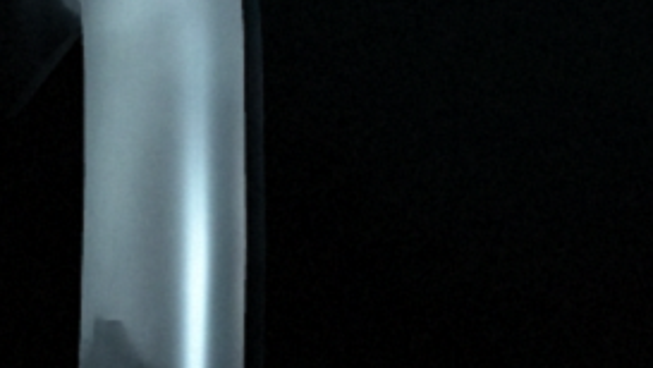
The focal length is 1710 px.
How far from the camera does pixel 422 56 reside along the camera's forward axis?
5.54 inches

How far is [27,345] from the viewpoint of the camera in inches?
4.40

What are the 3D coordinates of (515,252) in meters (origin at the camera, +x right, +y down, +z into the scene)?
(0.015, 0.005, 0.135)

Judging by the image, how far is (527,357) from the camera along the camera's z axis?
13.1 cm

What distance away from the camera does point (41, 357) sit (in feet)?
0.367

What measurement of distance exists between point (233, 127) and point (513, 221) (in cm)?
7.0

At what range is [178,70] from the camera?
0.071 meters

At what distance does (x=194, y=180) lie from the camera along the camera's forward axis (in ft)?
0.224

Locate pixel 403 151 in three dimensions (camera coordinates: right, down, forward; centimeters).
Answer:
(0.6, -0.3, 13.4)

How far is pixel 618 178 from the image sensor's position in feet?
0.472

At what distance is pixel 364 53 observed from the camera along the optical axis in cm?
13.8

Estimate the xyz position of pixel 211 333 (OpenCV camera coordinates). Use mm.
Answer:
(-4, 6, 66)

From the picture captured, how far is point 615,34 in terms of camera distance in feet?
0.508

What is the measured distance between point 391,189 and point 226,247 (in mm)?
65

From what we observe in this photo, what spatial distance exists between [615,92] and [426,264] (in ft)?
0.099
